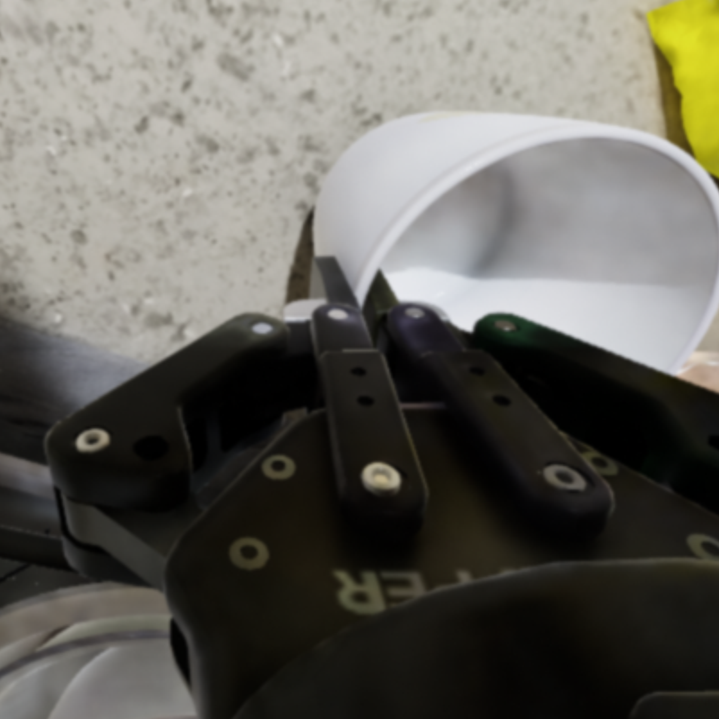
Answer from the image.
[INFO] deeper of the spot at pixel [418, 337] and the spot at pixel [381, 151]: The spot at pixel [381, 151].
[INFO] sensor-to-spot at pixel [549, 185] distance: 22 cm.
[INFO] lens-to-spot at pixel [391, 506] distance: 7 cm.
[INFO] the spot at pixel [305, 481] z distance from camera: 9 cm.
